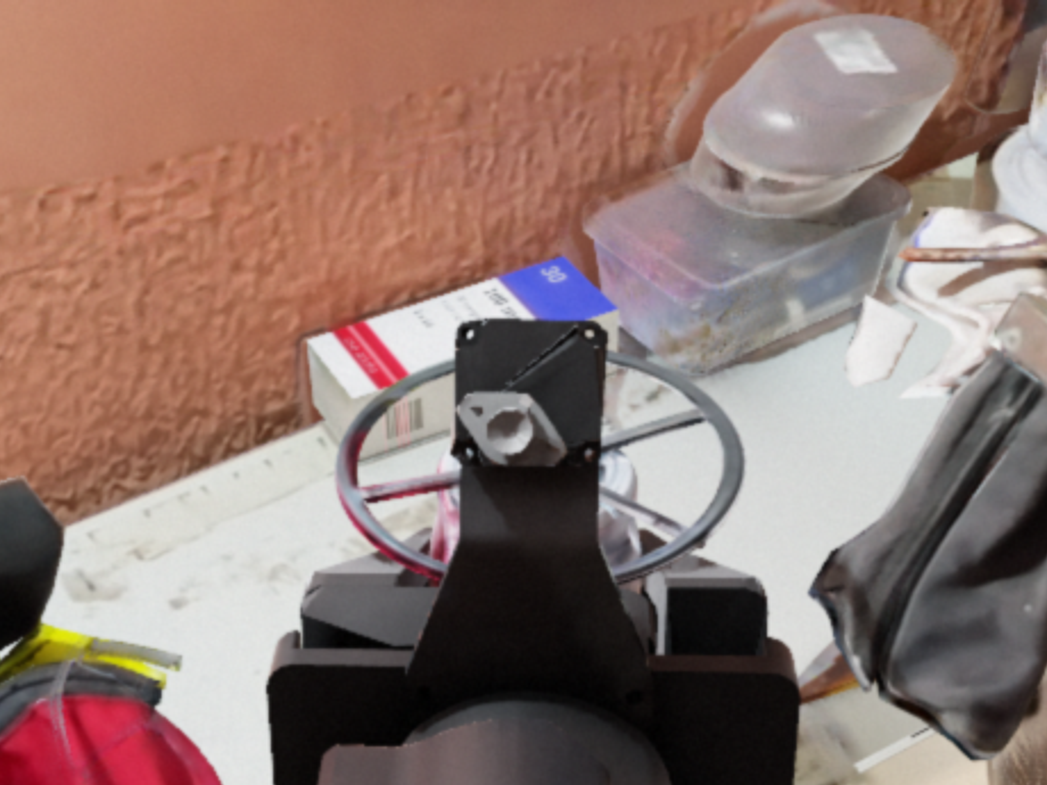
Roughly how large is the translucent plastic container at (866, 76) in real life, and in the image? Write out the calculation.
Actual span ≈ 9.3 cm
Opposite edges: (729, 206), (913, 23)
Apparent span = √((913 − 729)² + (206 − 23)²) = 260 px
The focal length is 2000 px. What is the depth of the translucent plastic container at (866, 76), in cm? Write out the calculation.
Distance from the camera = focal length × actual span / apparent span = 2000 × 9.3 / 260 = 71.5 cm
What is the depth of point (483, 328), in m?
0.342
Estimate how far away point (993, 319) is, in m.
0.435
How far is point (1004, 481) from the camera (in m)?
0.430
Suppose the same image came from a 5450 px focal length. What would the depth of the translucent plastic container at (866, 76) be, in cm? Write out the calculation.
Distance from the camera = focal length × actual span / apparent span = 5450 × 9.3 / 260 = 194.9 cm
